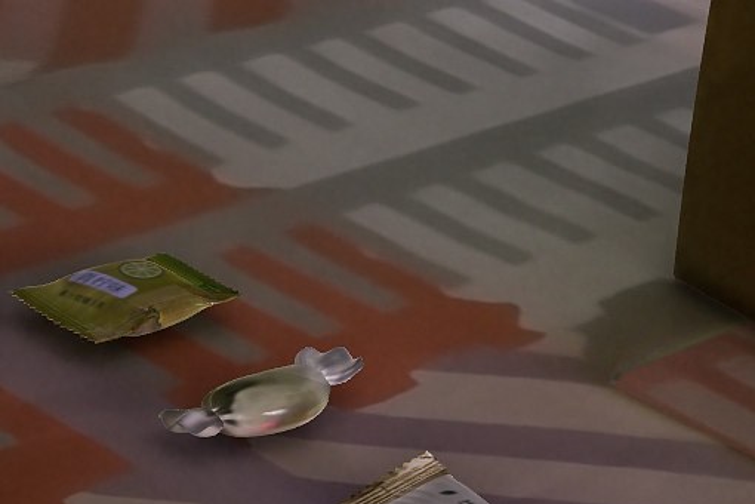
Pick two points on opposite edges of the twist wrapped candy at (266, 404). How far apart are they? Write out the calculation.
Real span ~ 1.5 cm
Opposite edges: (253, 373), (279, 431)
Span in pixels = sqrt((279 - 253)**2 + (431 - 373)**2) = 64 px
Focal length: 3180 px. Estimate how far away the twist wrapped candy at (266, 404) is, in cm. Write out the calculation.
Distance = focal length * real span / span in pixels = 3180 * 1.5 / 64 = 74.5 cm
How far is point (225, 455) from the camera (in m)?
0.70
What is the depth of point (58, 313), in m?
0.74
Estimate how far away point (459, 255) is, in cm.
81.0
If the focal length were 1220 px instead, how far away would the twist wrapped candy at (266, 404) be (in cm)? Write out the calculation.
Distance = focal length * real span / span in pixels = 1220 * 1.5 / 64 = 28.6 cm
